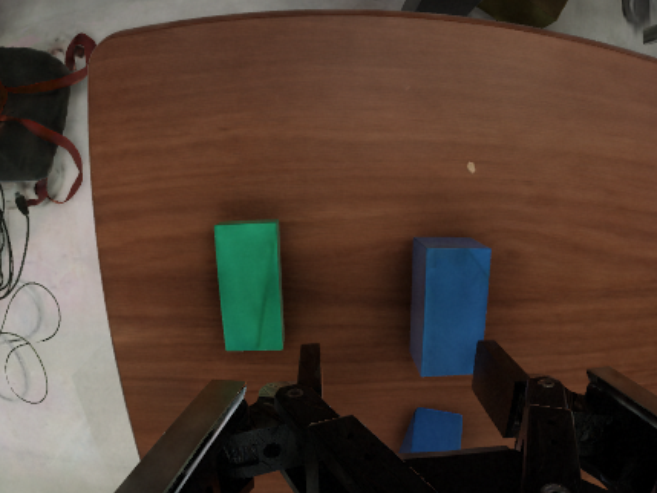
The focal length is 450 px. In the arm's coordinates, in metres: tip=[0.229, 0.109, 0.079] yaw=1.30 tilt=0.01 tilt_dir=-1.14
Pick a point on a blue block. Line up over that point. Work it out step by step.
Blue block: at (444, 284)
Going straight down, the gripper lands at: (380, 316)
Gap right in the picture ≈ 0.023 m
Gap up in the picture ≈ 0.025 m
Picture right, in the arm's axes = (cos(yaw), sin(yaw)) = (cos(1.30), sin(1.30)) = (0.267, 0.964)
Picture up, in the arm's axes = (-sin(yaw), cos(yaw)) = (-0.964, 0.267)
Move = gap right × picture right + gap up × picture up = 0.023 × (0.267, 0.964) + 0.025 × (-0.964, 0.267) = (-0.018, 0.029) m
Goal = tip + move = (0.229, 0.109) + (-0.018, 0.029) = (0.211, 0.138) m
Length of the move = √((-0.018)² + 0.029²) = 0.034 m
Lined up before the move (within 0.02 m)? 0.034 ≥ 0.02, so no
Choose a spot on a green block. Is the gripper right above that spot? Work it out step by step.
Green block: at (241, 314)
Going straight down, the gripper lands at: (380, 316)
Gap right in the picture ≈ -0.066 m
Gap up in the picture ≈ 0.007 m
Picture right, in the arm's axes = (cos(yaw), sin(yaw)) = (cos(1.30), sin(1.30)) = (0.267, 0.964)
Picture up, in the arm's axes = (-sin(yaw), cos(yaw)) = (-0.964, 0.267)
Move = gap right × picture right + gap up × picture up = -0.066 × (0.267, 0.964) + 0.007 × (-0.964, 0.267) = (-0.024, -0.062) m
Goal = tip + move = (0.229, 0.109) + (-0.024, -0.062) = (0.205, 0.047) m
Length of the move = √((-0.024)² + (-0.062)²) = 0.066 m
Lined up (within 0.02 m)? 0.066 ≥ 0.02, so no
